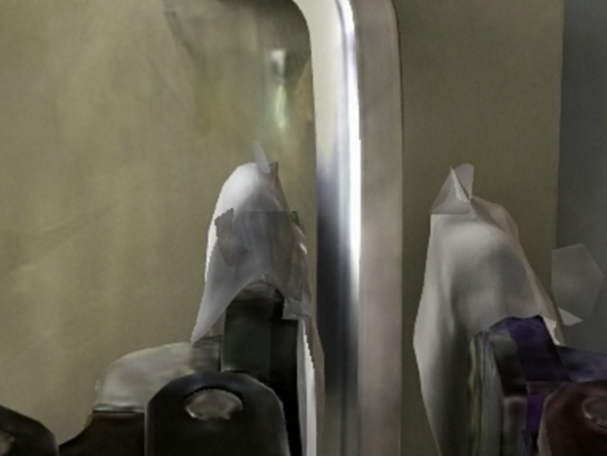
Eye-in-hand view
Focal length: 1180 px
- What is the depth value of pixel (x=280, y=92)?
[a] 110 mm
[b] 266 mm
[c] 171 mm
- [c]
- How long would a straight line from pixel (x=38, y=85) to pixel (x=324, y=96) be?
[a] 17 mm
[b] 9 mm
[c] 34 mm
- [c]
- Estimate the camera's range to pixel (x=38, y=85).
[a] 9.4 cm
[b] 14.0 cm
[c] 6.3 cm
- [b]
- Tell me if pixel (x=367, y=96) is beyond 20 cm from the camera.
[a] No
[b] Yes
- [a]
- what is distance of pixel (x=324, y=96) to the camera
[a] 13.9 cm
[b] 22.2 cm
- [a]
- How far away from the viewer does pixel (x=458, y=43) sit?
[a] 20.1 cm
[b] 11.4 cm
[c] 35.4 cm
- [a]
